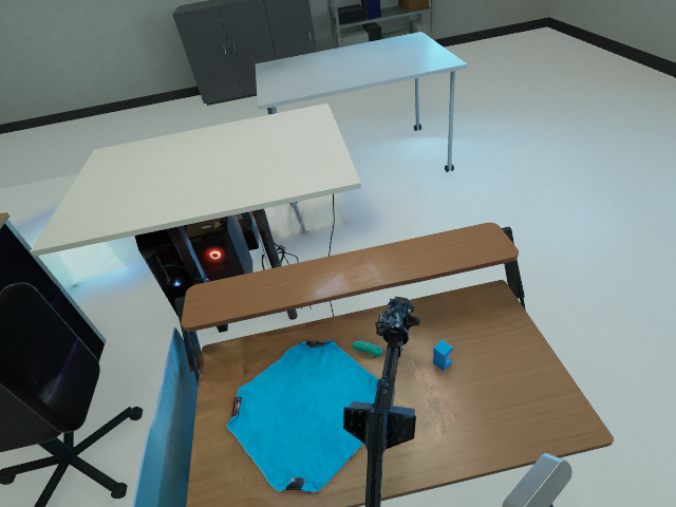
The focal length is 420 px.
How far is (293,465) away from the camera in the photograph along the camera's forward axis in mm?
820

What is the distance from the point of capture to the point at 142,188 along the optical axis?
1777mm

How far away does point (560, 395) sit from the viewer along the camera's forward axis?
2.810 feet

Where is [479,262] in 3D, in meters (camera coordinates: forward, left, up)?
(0.992, -0.337, -0.021)

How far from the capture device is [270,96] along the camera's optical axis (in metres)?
2.407

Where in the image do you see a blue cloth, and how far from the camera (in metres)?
(305,451), 0.838 metres

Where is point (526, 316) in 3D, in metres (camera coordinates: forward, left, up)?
(1.016, -0.461, -0.154)

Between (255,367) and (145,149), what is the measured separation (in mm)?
1540

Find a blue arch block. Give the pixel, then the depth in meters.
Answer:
(440, 353), 0.900 meters

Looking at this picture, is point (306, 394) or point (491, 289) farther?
point (491, 289)

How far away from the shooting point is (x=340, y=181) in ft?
5.266

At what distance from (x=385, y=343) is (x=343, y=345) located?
0.101 meters

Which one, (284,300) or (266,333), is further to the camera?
(266,333)

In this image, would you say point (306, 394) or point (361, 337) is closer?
point (306, 394)

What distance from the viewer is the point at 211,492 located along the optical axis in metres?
0.805

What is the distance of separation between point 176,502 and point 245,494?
0.213 metres

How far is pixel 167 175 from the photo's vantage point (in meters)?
1.834

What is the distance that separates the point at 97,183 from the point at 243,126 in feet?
2.412

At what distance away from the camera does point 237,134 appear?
2.068 m
